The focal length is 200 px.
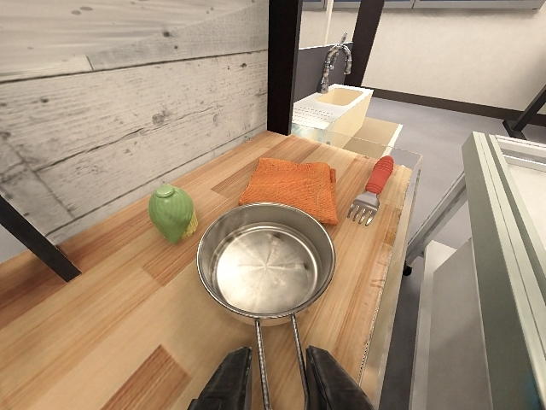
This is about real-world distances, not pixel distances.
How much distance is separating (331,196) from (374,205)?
0.04 metres

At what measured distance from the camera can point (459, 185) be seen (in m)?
0.48

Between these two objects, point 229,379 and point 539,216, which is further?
point 539,216

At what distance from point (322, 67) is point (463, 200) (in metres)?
0.47

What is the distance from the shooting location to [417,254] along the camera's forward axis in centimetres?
64.3

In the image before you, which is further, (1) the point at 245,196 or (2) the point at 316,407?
(1) the point at 245,196

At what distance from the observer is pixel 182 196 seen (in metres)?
0.16

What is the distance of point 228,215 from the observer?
16.8cm

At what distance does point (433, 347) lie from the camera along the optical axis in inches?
15.77

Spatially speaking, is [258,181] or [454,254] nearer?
[258,181]

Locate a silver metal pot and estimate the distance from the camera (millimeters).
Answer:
[252,264], 164 millimeters

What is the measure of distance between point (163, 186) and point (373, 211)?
19.3cm

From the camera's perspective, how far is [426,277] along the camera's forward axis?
1.756 ft

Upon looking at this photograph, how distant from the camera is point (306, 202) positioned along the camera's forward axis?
212mm

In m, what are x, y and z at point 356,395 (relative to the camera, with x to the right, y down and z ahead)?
(0.027, 0.062, 0.066)

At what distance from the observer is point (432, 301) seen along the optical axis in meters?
0.48

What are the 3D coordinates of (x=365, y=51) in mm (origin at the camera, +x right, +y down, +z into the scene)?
(268, -443, 584)

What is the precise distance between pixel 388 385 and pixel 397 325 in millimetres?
158

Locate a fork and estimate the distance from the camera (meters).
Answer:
(373, 203), 0.209 meters
